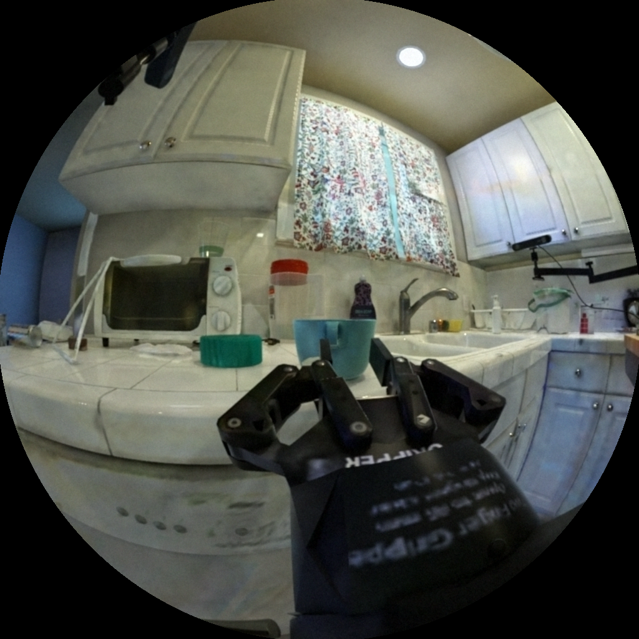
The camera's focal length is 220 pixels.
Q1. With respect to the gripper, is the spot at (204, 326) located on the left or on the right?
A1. Left

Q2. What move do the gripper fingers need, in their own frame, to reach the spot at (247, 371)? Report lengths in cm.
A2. Left 11.5 centimeters / down 7.1 centimeters / forward 8.3 centimeters

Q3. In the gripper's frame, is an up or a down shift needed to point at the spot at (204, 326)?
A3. Down

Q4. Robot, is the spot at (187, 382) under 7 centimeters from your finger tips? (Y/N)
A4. N

